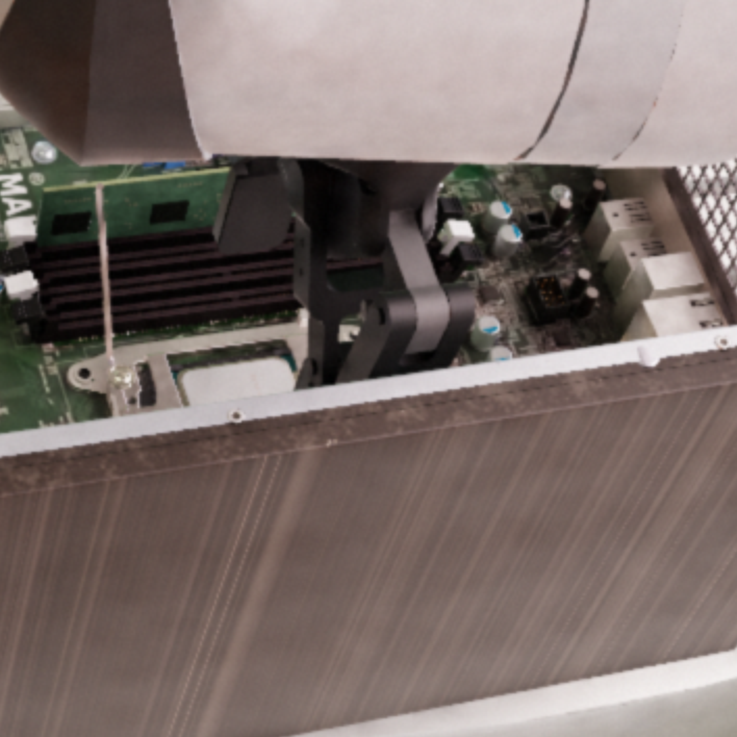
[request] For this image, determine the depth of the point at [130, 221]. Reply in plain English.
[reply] 0.842 m from the camera.
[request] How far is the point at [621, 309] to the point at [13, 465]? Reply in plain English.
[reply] Straight line: 0.316 m.
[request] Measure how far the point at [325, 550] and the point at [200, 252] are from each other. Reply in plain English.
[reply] Around 0.195 m, point to point.
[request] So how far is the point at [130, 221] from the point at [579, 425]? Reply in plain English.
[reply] approx 0.226 m
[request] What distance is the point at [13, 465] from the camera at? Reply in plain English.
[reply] I'd say 0.615 m.
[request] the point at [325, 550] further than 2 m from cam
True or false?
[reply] False
